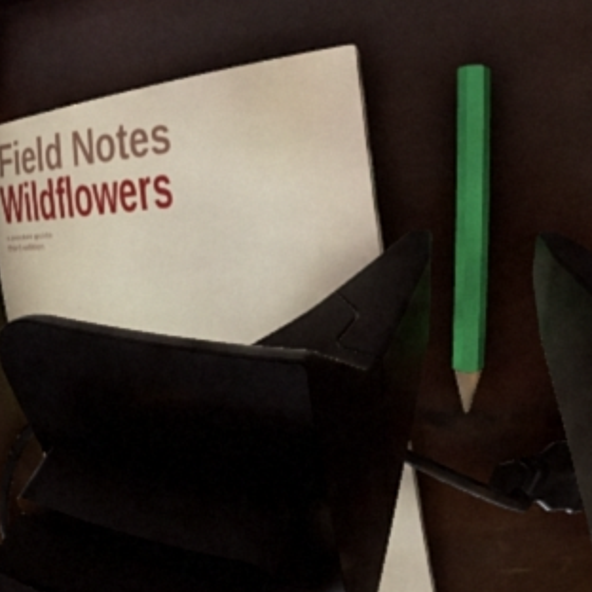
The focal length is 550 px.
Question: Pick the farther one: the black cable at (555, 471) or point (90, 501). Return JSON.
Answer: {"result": "black cable at (555, 471)"}

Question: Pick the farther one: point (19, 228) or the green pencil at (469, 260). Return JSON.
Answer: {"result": "point (19, 228)"}

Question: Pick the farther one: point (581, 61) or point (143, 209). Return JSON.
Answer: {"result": "point (143, 209)"}

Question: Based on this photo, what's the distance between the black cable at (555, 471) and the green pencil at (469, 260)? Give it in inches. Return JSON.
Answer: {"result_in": 2}

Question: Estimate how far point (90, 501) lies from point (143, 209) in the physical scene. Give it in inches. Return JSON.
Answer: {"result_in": 4}

